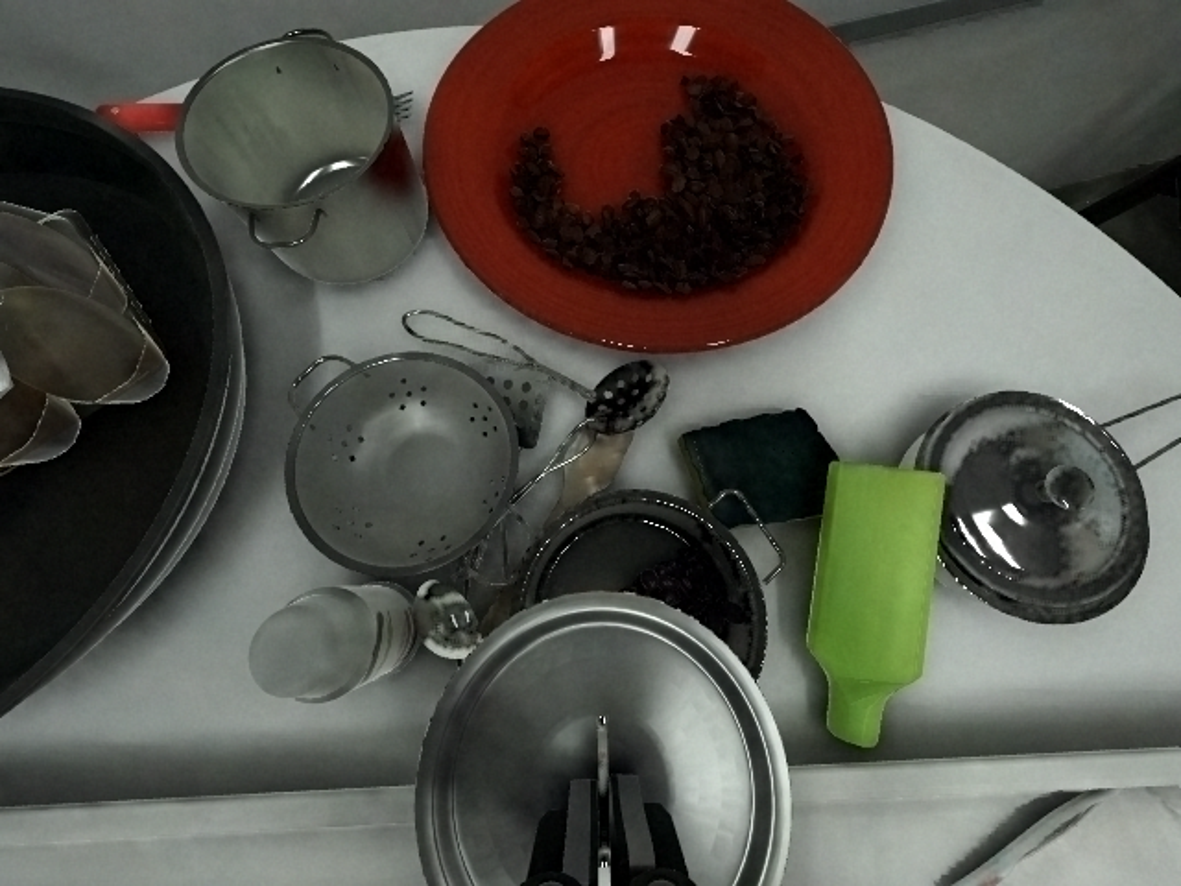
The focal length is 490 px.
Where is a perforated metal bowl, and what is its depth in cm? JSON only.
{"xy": [430, 473], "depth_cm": 23.9}
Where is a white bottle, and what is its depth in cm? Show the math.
Location: (357, 652)
Endpoints: (325, 586), (340, 697)
Size in pixels = sqrt((340 - 325)^2 + (697 - 586)^2) = 112 px
Physical size: about 3.9 cm
Distance from the camera = focal length * physical size / size in pixels = 490 * 3.9 / 112 = 17.1 cm
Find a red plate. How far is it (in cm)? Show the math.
Location: (484, 96)
Endpoints: (424, 177), (892, 177)
Size in pixels = 892 - 424 = 468 px
Physical size: about 25.1 cm
Distance from the camera = focal length * physical size / size in pixels = 490 * 25.1 / 468 = 26.3 cm
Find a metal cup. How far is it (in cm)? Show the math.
Location: (310, 202)
Endpoints: (246, 225), (388, 83)
Size in pixels = sqrt((388 - 246)^2 + (225 - 83)^2) = 201 px
Physical size: about 9.0 cm
Distance from the camera = focal length * physical size / size in pixels = 490 * 9.0 / 201 = 21.9 cm
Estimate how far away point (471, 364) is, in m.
0.263
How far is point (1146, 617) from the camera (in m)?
0.230
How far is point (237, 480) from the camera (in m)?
0.247
